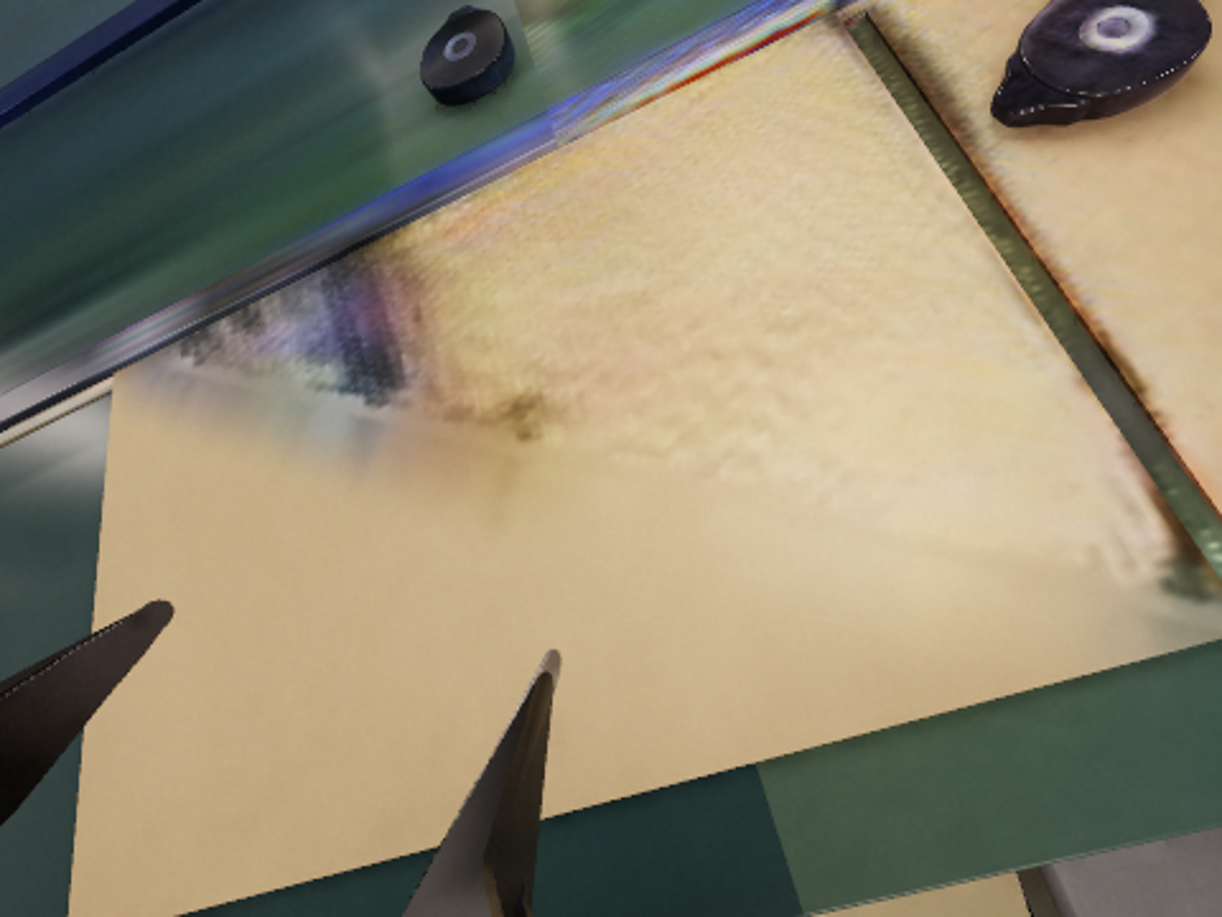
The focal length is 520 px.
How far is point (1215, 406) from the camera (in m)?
0.201
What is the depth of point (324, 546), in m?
0.296
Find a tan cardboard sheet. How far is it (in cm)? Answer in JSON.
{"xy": [765, 360], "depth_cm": 25.5}
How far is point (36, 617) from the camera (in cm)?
34.8
